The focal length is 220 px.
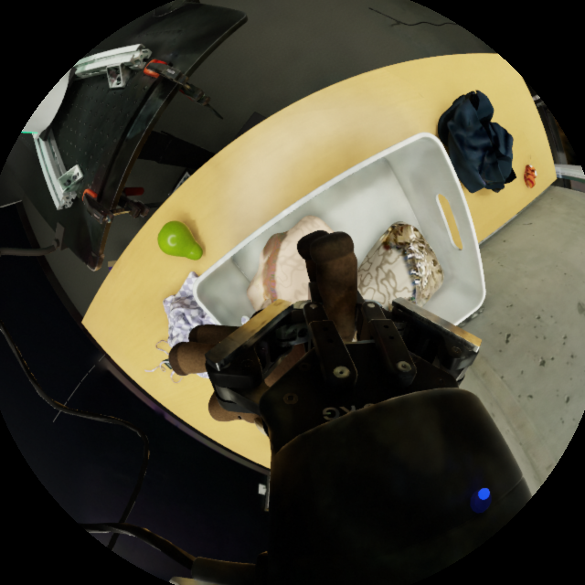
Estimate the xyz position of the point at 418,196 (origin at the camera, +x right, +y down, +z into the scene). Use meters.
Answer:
(0.220, -0.168, 0.310)

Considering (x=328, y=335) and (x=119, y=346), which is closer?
(x=328, y=335)

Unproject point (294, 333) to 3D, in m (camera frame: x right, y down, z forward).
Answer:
(0.001, 0.023, 0.123)

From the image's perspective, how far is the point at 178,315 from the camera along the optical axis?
401 mm

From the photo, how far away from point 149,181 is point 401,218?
4.326 feet

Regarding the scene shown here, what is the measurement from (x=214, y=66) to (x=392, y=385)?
1.509 meters

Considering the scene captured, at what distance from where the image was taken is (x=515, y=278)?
0.849 ft

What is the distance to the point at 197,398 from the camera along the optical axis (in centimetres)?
62.1

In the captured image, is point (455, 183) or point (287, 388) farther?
point (455, 183)

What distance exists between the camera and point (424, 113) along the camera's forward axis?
10.75 inches

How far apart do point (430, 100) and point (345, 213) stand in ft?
1.105

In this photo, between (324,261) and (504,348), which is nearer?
(324,261)

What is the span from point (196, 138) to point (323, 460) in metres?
1.322

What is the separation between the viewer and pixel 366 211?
0.371 m

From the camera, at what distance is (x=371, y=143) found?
0.315m

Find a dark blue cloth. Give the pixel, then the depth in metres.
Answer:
(473, 144), 0.219 metres

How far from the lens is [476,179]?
25.8 cm

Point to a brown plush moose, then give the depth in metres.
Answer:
[335, 251], 0.118 metres

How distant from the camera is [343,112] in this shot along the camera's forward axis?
0.291 metres
